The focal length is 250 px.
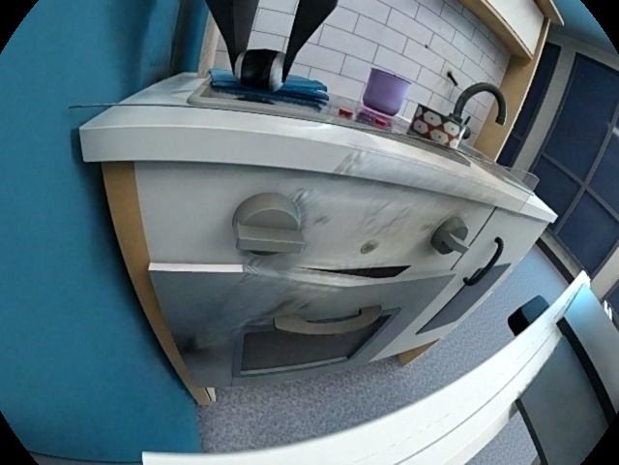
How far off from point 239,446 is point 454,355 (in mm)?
811

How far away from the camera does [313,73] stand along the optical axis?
0.323 meters

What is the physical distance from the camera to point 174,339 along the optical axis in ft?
0.690

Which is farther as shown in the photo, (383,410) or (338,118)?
(383,410)

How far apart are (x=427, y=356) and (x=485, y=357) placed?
0.341m

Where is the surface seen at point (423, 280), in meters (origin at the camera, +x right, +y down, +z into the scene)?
(0.130, 0.055, 0.257)

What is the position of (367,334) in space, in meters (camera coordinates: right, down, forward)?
(0.086, 0.153, 0.340)

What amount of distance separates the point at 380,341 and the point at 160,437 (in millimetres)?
347

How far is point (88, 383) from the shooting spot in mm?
79

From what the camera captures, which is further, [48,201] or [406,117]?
[406,117]

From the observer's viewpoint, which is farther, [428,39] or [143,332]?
[428,39]

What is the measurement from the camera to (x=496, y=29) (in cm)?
27.0

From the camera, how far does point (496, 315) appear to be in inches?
39.14

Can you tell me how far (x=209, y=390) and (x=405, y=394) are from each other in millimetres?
577

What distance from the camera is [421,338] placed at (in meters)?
0.482

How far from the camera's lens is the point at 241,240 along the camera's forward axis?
127 mm

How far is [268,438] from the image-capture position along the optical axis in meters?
0.448
